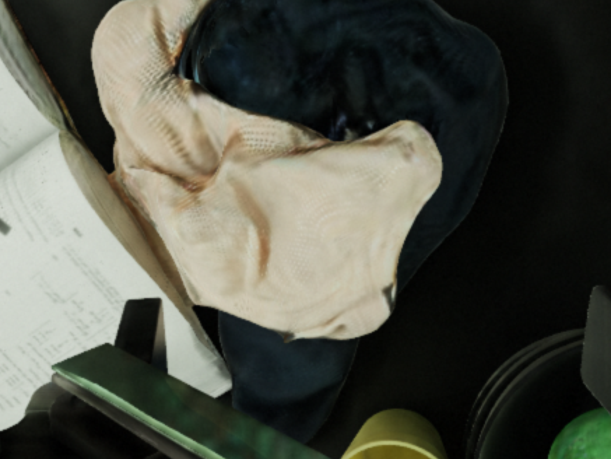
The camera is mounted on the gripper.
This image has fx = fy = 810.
[request] What's the length of the vector from the surface at column 585, row 246 to the surface at column 252, row 21?
[reply] 24.5 centimeters.
[request] From the surface at column 298, row 444, how far is the surface at column 13, row 129?
[reply] 47.1 centimeters.
[request] What depth does the camera see the surface at column 266, row 346 at?
[reply] 51.3 centimeters.
[request] I want to know how far the surface at column 263, row 170 is from the surface at column 27, row 284.
[reply] 18.1 centimeters.
